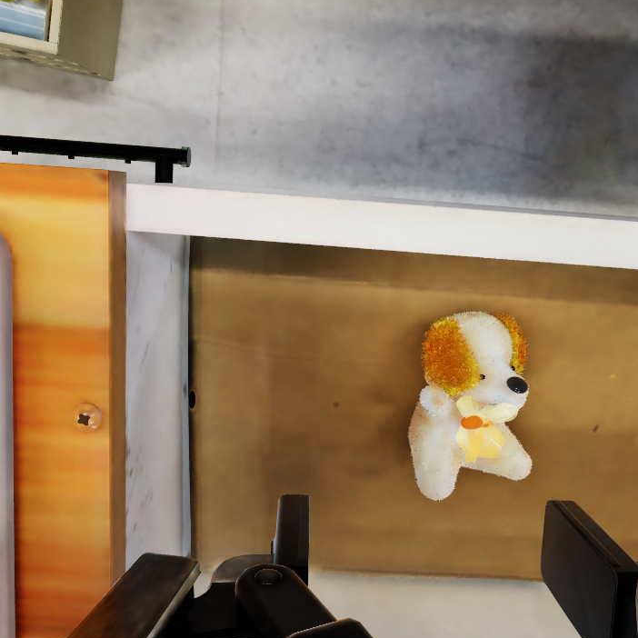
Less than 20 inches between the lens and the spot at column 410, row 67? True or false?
false
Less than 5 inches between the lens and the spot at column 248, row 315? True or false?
false
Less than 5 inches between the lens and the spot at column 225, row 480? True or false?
false
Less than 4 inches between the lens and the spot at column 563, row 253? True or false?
false
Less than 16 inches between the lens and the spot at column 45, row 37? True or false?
false
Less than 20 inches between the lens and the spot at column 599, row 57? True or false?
false
